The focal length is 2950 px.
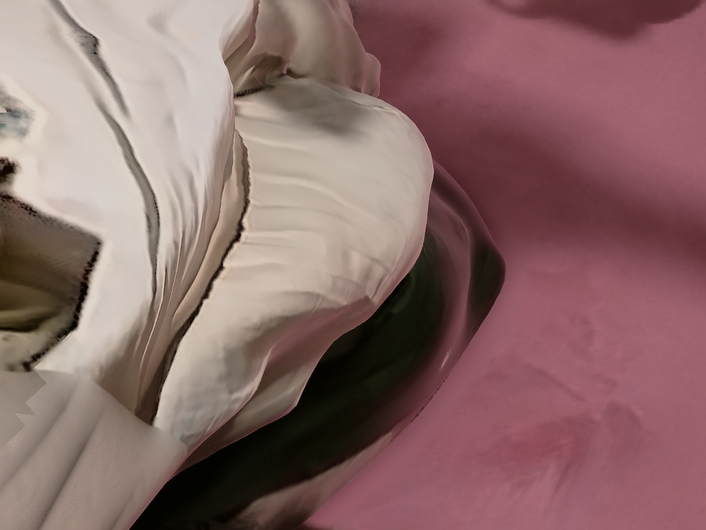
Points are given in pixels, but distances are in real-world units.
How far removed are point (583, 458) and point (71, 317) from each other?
0.393 m

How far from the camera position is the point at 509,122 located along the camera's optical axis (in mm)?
1581

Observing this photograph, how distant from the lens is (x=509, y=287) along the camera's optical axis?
1518 mm

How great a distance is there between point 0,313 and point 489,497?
400 millimetres

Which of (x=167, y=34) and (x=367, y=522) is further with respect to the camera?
(x=367, y=522)

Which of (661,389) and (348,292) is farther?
(661,389)

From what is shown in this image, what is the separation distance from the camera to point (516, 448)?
144.9 centimetres

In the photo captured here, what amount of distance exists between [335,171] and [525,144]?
251mm

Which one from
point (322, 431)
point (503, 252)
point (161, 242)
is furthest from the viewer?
point (503, 252)

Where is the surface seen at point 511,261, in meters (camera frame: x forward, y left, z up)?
(1.527, -0.082, 0.002)

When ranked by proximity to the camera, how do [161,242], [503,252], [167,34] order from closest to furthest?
[161,242] < [167,34] < [503,252]

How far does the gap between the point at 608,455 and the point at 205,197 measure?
1.011 ft

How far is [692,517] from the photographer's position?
4.602 feet

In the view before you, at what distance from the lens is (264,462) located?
4.655 ft

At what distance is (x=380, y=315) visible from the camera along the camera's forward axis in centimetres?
139.6

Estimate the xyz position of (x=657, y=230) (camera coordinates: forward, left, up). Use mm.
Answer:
(1512, -156, 17)

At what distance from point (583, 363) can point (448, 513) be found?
10.6cm

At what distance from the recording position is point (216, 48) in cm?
129.2

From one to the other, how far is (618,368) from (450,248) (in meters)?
0.103

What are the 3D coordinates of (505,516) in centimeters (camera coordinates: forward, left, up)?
(142.5, -7.4, -12.1)

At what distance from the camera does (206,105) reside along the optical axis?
1.250m

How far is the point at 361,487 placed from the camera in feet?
4.763

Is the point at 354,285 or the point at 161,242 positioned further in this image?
the point at 354,285
